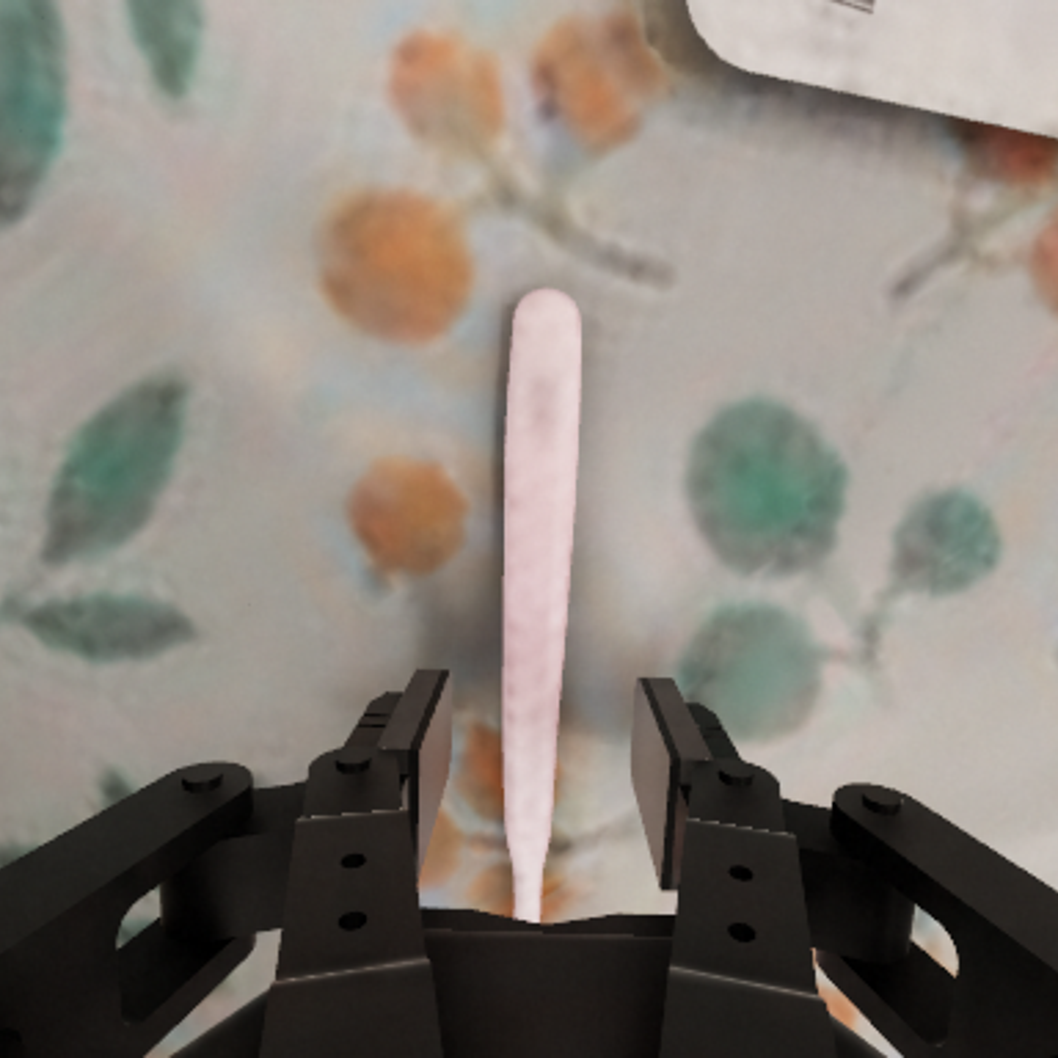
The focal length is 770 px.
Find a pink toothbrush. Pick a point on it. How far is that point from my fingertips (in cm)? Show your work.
Where the fingertips would meet: at (542, 732), depth ≈ 14.7 cm
Pink toothbrush: at (535, 681), depth ≈ 15.1 cm
Forward = object depth - fingertip depth = 15.1 - 14.7 = 0.4 cm
Right of the fingertips ≈ -0.1 cm
Down from the fingertips ≈ -0.9 cm
Straight-line distance = √(forward² + right² + down²) = √(0.4² + (-0.1)² + (-0.9)²) = 1.0 cm
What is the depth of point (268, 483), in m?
0.15
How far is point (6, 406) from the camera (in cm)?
14.8
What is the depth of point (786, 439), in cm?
15.2
